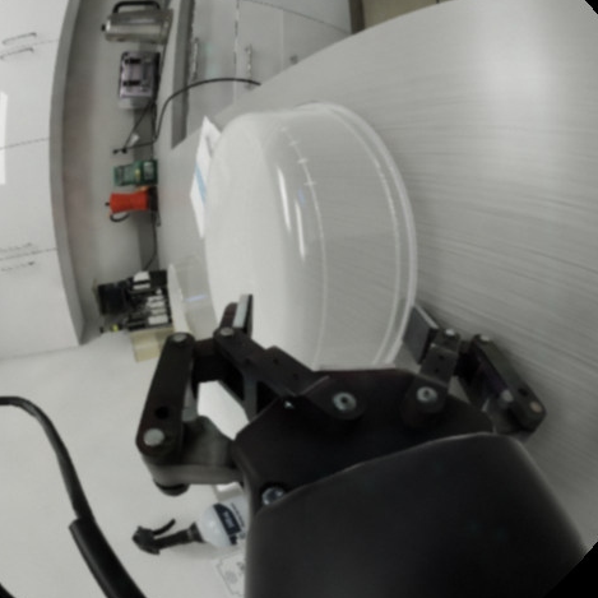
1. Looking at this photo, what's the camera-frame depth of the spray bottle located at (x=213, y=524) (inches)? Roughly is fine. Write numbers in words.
Sixteen inches
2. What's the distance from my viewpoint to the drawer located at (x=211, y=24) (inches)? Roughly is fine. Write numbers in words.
Twenty-five inches
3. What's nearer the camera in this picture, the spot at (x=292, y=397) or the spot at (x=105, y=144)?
The spot at (x=292, y=397)
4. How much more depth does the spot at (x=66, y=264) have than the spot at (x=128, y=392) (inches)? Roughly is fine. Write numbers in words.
Seven inches
